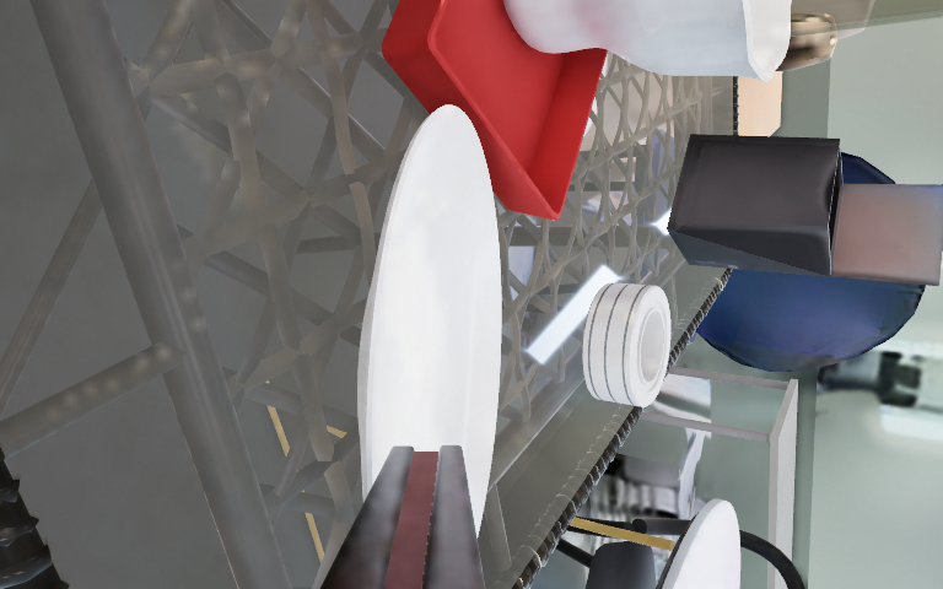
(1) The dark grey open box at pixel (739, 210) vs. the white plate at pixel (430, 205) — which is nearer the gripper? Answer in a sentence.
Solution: Considering the dark grey open box at pixel (739, 210) and the white plate, the one nearest the gripper tips turns out to be the white plate.
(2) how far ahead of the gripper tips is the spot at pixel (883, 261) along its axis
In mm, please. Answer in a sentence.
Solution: The gripper's remaining advance to be level with the spot at pixel (883, 261) is 337 millimetres.
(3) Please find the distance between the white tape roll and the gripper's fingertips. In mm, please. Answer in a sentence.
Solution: From the end effector fingertips to the white tape roll it is 238 millimetres.
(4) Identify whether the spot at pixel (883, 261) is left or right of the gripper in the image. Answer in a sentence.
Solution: Compared with the jaws, the spot at pixel (883, 261) is off to the right.
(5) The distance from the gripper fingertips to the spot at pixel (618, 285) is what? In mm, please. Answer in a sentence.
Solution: The spot at pixel (618, 285) sits 267 millimetres from the gripper's fingertips.
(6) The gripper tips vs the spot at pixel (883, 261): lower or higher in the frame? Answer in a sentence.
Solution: In the frame, the gripper tips appear lower than the spot at pixel (883, 261).
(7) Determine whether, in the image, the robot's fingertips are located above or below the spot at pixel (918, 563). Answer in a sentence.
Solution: In the image, the robot's fingertips are above the spot at pixel (918, 563).
